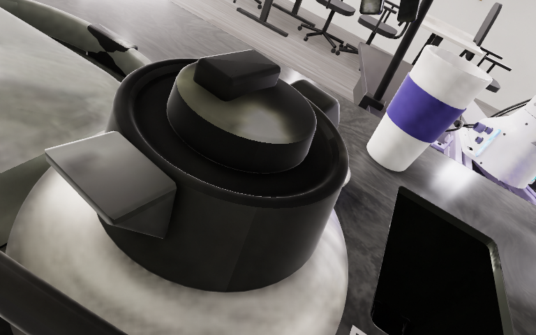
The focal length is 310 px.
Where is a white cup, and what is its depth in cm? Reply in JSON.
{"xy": [434, 104], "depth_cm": 38.1}
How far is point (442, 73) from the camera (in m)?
0.363
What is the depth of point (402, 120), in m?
0.412
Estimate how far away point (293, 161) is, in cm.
10.7
